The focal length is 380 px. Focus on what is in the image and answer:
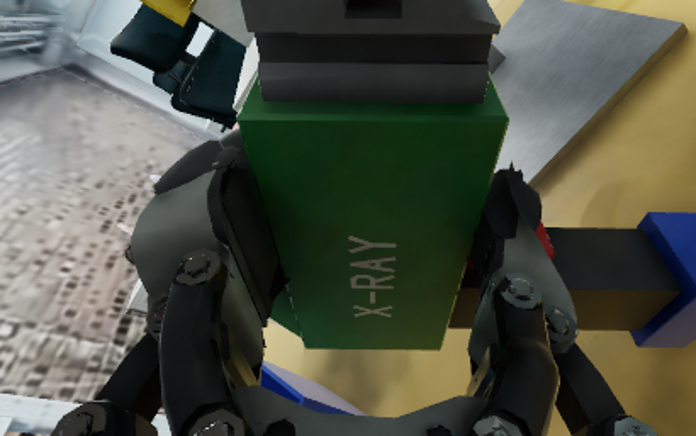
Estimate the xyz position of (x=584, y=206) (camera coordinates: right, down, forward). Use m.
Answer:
(0.162, -0.009, 0.245)

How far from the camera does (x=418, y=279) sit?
0.126 meters

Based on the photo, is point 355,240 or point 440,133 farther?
point 355,240

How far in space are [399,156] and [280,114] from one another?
0.093 ft

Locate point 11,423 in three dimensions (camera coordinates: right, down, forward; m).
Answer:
(-0.740, 0.450, 0.949)

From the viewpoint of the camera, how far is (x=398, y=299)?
0.448ft

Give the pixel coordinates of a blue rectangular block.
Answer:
(688, 314)

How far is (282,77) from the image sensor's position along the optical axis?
8.2cm

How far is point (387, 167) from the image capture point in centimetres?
9.0

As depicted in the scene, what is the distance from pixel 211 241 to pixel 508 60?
362 mm

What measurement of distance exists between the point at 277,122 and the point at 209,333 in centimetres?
4.4

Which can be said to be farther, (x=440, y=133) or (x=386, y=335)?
(x=386, y=335)

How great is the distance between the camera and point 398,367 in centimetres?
33.5

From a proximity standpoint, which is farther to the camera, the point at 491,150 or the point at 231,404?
the point at 491,150

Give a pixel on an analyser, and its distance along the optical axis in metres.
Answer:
(369, 119), 0.081 metres

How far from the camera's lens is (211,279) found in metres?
0.079

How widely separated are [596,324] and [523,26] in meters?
0.312

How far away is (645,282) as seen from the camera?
0.140 m

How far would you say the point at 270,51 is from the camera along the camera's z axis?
0.082 metres
